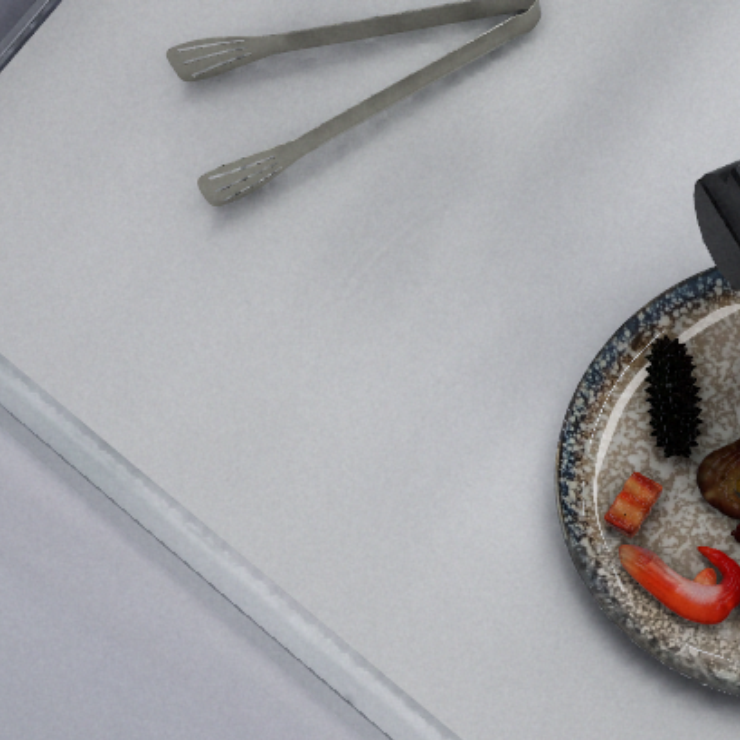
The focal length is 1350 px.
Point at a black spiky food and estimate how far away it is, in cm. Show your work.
Pixel: (670, 424)
Edge pixels: (665, 335), (680, 455)
Apparent size = √((680 − 665)² + (455 − 335)²) = 121 px
Real size ≈ 7.7 cm
Depth = focal length × real size / apparent size = 1350 × 7.7 / 121 = 85.9 cm
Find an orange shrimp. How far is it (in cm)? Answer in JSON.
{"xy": [722, 599], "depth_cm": 77.7}
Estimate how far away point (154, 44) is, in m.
1.04
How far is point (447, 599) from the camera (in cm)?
84.4
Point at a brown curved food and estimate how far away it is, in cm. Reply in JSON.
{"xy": [721, 473], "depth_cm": 79.9}
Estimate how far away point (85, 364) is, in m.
0.96
